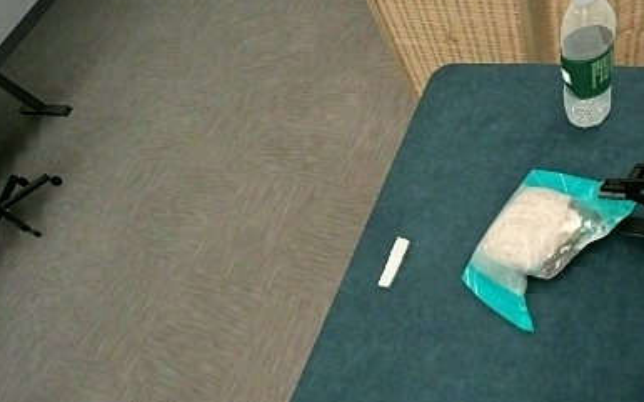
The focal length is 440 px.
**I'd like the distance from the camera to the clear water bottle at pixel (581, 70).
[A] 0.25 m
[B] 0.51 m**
[B] 0.51 m

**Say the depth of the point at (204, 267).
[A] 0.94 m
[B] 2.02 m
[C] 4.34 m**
[B] 2.02 m

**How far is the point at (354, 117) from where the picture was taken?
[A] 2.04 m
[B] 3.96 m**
[A] 2.04 m

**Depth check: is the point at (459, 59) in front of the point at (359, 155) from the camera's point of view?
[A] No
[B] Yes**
[B] Yes

